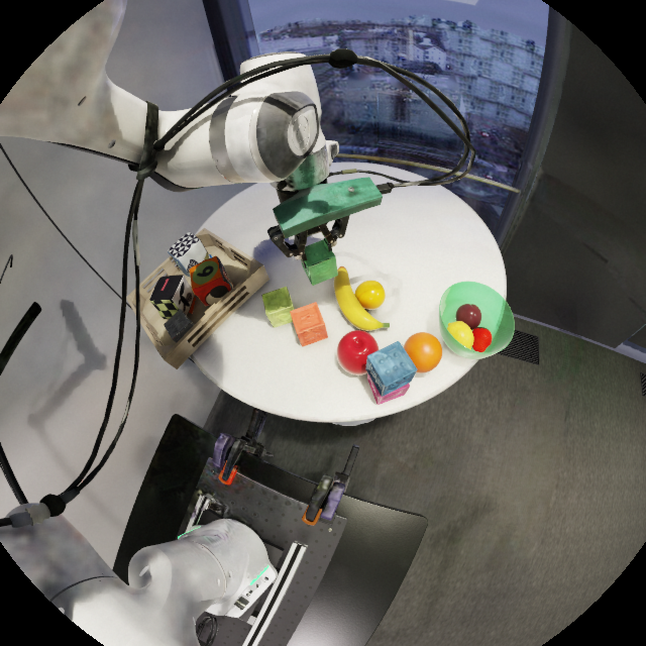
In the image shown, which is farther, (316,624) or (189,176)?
(316,624)

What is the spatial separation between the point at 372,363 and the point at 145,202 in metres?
0.988

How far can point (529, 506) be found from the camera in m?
0.984

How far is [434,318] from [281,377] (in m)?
0.327

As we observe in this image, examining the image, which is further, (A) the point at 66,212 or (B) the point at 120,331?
(A) the point at 66,212

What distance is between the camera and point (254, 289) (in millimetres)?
597

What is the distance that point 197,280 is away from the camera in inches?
21.29

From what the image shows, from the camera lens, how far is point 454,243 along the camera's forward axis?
2.037ft

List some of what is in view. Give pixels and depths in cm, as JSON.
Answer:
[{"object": "yellow banana", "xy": [365, 321], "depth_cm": 49.6}, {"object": "blue cube", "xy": [384, 368], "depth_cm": 37.1}, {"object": "yellow green cube", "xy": [283, 303], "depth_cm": 51.3}, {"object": "orange cube", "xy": [314, 324], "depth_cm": 48.5}, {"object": "toy apple", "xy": [349, 344], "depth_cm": 43.3}, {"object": "green bowl", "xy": [498, 309], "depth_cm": 44.6}]

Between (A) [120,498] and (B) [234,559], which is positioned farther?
(A) [120,498]

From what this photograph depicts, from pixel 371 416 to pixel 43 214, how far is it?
3.320 ft

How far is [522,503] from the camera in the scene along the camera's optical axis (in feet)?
3.307

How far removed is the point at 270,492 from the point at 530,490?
160.8 centimetres

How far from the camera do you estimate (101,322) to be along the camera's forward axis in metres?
0.742

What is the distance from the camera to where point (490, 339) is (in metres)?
0.436

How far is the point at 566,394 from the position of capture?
1271 millimetres

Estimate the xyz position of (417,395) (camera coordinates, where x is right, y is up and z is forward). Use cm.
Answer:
(16.7, -12.8, 44.5)

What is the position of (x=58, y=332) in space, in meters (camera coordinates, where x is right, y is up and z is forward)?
(-0.861, -0.031, 0.570)
